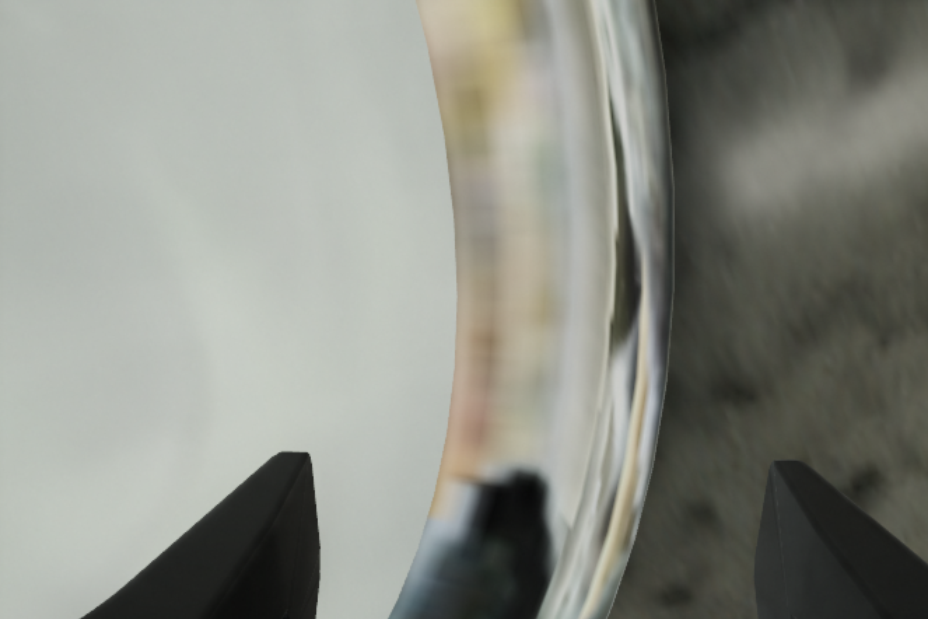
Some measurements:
the surface at (x=7, y=58) sideways distance from gripper: 5.2 centimetres to the left
the surface at (x=368, y=11) left or right of hand: left
fingertip-to-surface at (x=641, y=226) lateral offset: 1.0 centimetres to the right
approach-axis distance from the jaw tips to the surface at (x=368, y=11): 3.0 centimetres
forward TCP travel left to the surface at (x=641, y=226): 1.8 centimetres
